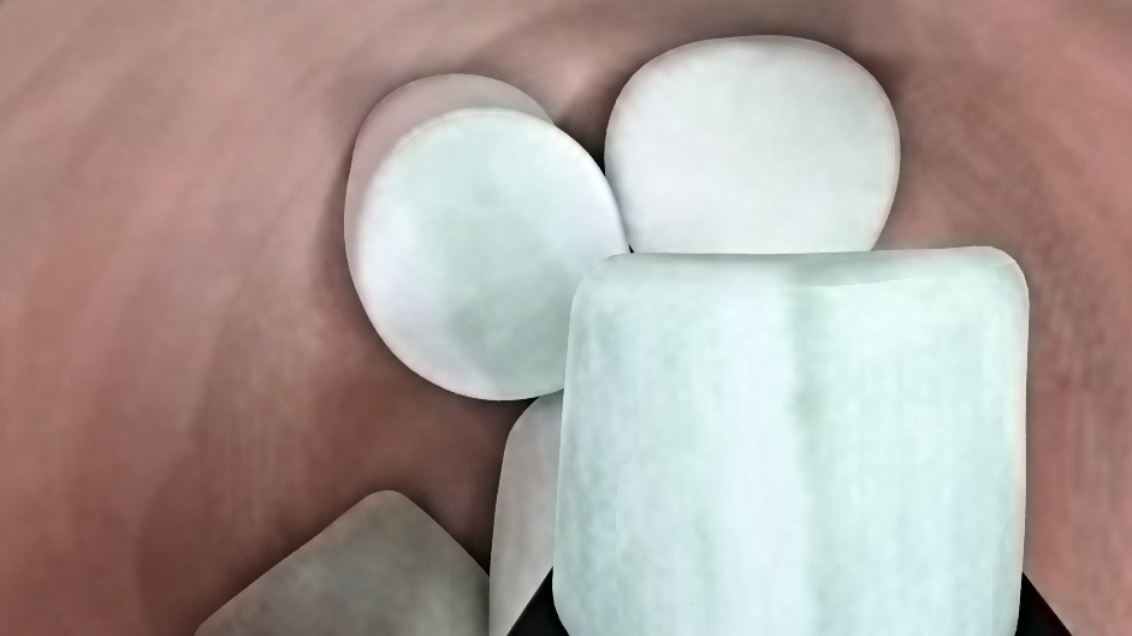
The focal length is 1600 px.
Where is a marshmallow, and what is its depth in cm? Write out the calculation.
Location: (719, 501)
Opposite edges: (554, 531), (1023, 540)
Size in the image = √((1023 − 554)² + (540 − 531)²) = 469 px
Physical size ≈ 2.5 cm
Distance from the camera = focal length × physical size ÷ size in the image = 1600 × 2.5 ÷ 469 = 8.5 cm
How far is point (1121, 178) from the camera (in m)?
0.162
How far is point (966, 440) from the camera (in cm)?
8.0
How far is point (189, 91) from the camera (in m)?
0.144
